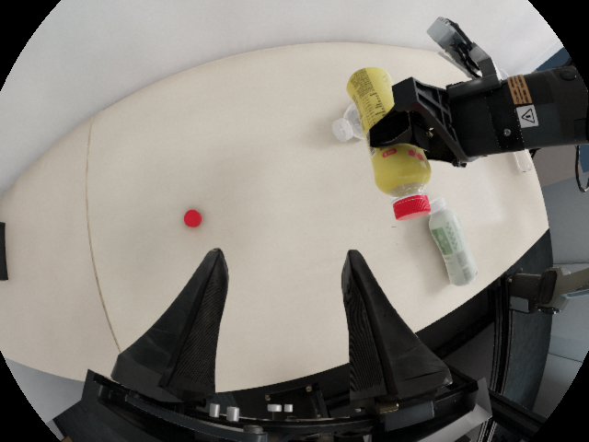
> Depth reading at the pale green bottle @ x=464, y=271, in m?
The pale green bottle @ x=464, y=271 appears at a camera distance of 0.315 meters.
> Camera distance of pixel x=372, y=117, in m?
Along the camera's viewing axis, pixel x=372, y=117 is 0.210 meters out.
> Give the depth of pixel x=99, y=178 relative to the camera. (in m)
The photo places pixel x=99, y=178 at a depth of 0.353 meters.
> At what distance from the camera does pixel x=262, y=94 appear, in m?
Along the camera's viewing axis, pixel x=262, y=94 is 0.396 meters out.
